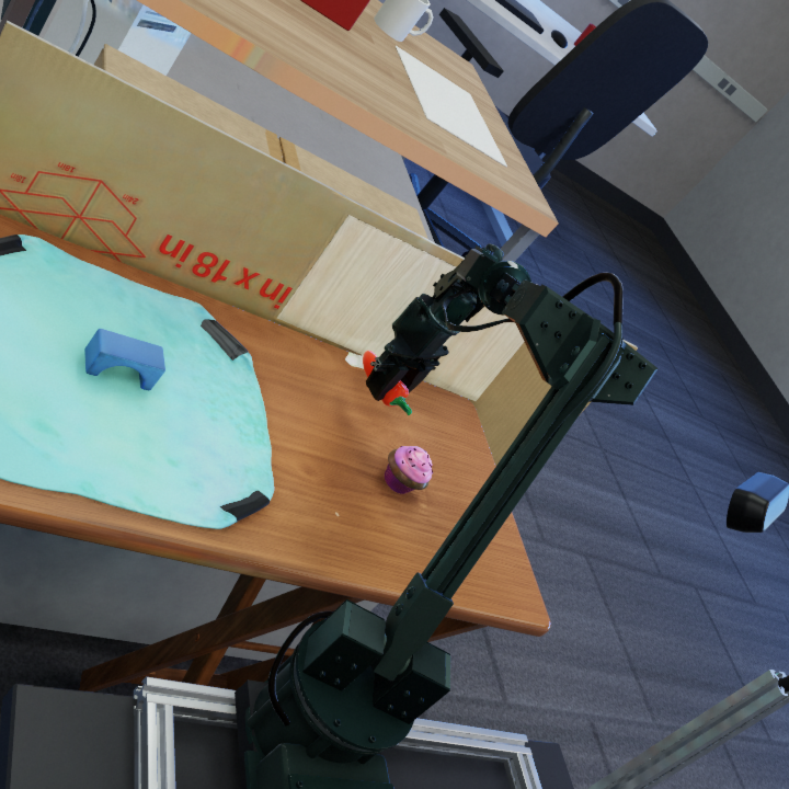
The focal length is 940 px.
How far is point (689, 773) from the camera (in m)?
2.198
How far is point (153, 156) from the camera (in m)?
0.871
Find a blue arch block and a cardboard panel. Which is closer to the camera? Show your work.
Blue arch block: pixel (103, 342), depth: about 78.2 cm
Cardboard panel: pixel (319, 259), depth: about 99.6 cm
Compare the depths: 78.2 < 99.6
Answer: blue arch block
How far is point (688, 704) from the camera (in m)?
2.395
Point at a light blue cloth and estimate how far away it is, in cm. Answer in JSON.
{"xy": [185, 454], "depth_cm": 79.9}
